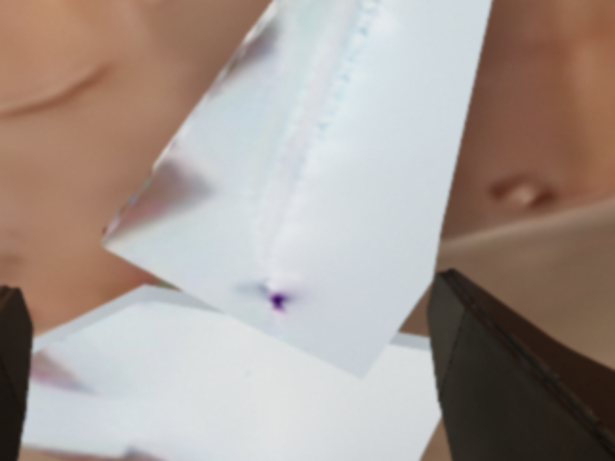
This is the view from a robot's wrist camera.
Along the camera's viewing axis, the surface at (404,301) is 16 centimeters out.
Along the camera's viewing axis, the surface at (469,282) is 14 centimeters out.
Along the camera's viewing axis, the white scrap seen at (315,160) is 14 centimeters out.
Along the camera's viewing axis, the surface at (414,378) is 19 centimeters out.
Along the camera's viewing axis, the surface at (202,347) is 18 centimeters out.
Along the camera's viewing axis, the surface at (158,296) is 17 centimeters out.
